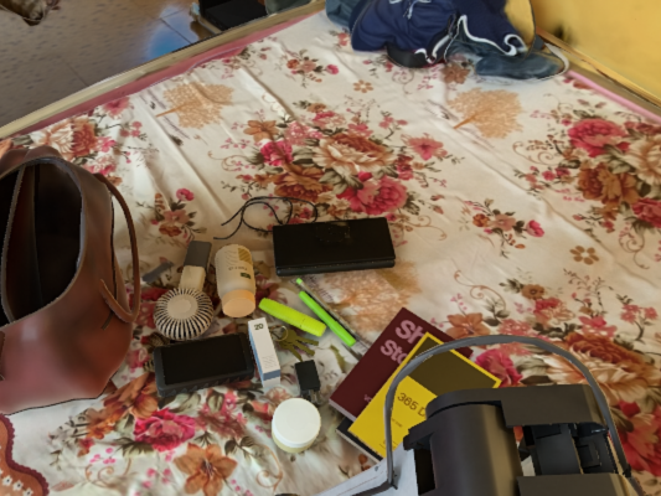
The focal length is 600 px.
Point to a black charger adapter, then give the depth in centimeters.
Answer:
(306, 377), 82.6 centimeters

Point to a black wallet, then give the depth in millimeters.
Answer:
(356,236), 977 millimeters

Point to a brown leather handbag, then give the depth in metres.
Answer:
(8, 230), 0.756 metres

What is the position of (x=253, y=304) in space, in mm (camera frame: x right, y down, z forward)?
(-112, 82, 879)

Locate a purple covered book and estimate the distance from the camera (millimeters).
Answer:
[398,349], 852 millimeters

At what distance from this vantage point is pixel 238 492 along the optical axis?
74.0cm

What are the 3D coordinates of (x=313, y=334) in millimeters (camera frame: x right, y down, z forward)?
(-26, 126, 883)

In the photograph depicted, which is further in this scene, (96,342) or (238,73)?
(238,73)

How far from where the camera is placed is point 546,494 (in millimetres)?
391

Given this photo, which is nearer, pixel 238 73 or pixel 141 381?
pixel 141 381

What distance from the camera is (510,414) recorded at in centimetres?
42.7

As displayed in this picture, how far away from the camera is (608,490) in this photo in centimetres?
39.0

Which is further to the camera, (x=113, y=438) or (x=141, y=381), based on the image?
(x=141, y=381)

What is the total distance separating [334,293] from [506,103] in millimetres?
570

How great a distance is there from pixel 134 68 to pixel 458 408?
108.9 centimetres

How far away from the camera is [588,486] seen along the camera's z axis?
15.44 inches

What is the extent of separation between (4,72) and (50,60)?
14.4 centimetres

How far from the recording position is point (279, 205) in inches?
41.65

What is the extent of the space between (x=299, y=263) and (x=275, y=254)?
0.041 metres

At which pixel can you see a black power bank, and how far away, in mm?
(191, 362), 818 mm

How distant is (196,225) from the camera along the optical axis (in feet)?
3.343

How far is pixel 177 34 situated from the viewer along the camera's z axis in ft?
6.843
